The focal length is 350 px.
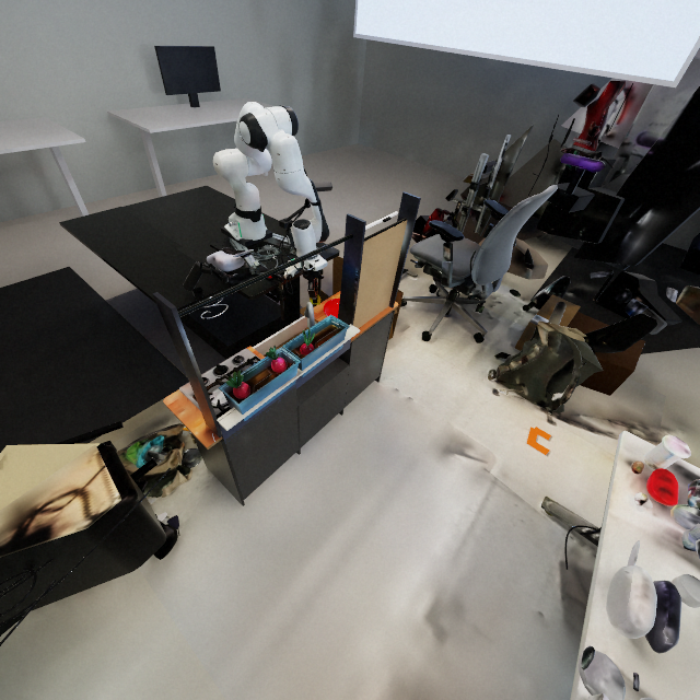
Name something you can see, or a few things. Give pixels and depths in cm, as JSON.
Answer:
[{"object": "teal planter", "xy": [260, 388], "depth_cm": 111.4}]

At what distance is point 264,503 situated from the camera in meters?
1.574

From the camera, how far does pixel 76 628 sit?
1.214 metres

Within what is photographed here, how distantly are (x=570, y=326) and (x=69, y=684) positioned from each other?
2957 millimetres

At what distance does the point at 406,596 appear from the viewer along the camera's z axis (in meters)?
1.370

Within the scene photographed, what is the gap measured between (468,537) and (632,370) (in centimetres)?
147.5

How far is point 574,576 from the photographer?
1.477 metres

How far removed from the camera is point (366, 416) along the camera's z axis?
196.9 cm

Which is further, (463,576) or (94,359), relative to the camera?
(94,359)

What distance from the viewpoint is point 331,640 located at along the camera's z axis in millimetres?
1254

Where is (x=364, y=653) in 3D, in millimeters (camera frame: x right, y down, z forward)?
(52, 1076, 1237)

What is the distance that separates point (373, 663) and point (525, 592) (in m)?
0.672

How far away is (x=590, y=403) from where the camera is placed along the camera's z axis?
219.9 cm

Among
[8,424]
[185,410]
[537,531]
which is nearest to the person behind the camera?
[185,410]

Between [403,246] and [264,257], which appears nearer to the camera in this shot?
[403,246]

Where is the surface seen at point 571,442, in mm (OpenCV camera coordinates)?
(1251, 522, 1970)

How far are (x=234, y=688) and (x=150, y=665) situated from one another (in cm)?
29.4

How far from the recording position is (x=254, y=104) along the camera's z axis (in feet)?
4.152
